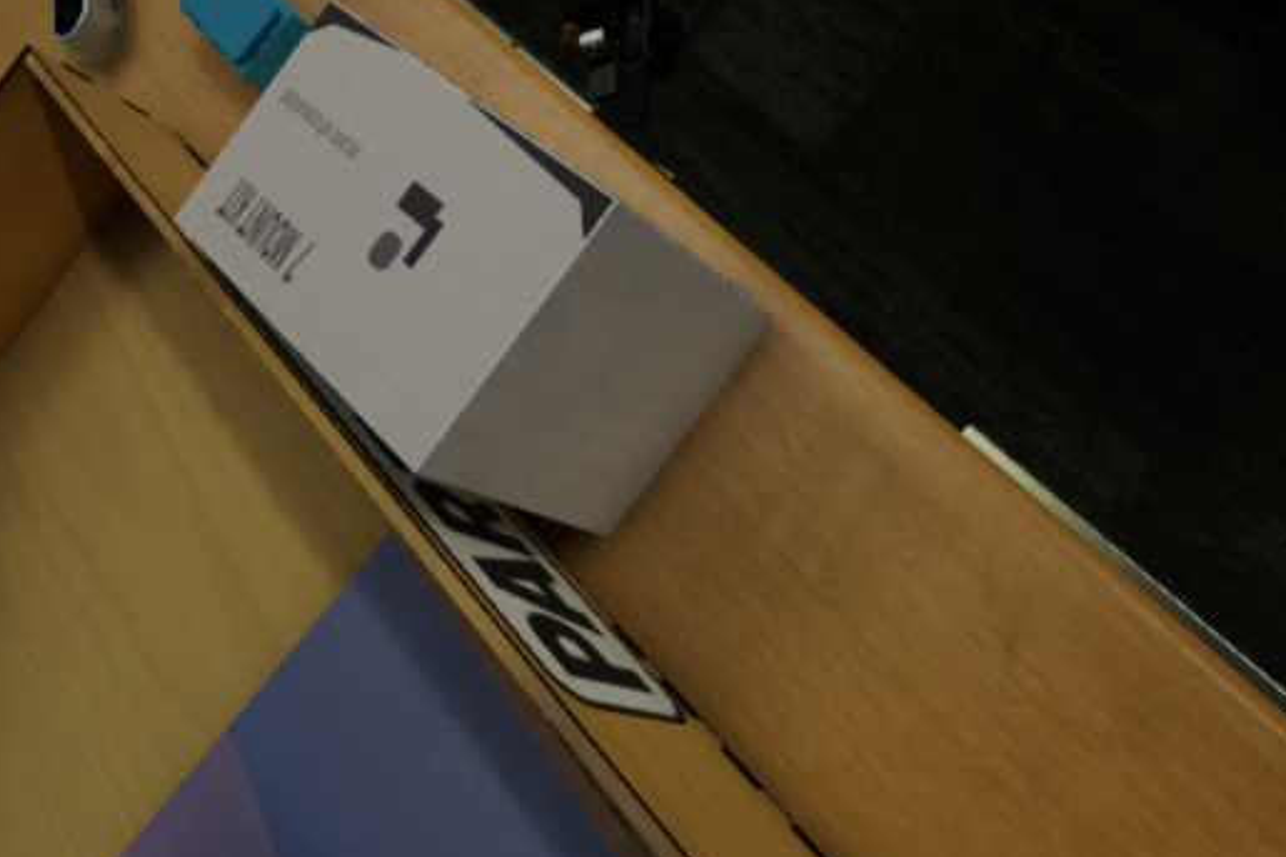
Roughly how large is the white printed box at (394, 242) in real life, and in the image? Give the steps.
Real span ≈ 15.6 cm
Endpoints: (240, 127), (672, 451)
Span in the image = √((672 − 240)² + (451 − 127)²) = 540 px
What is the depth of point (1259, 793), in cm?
27.7
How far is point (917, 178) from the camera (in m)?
1.426
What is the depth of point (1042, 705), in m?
0.305
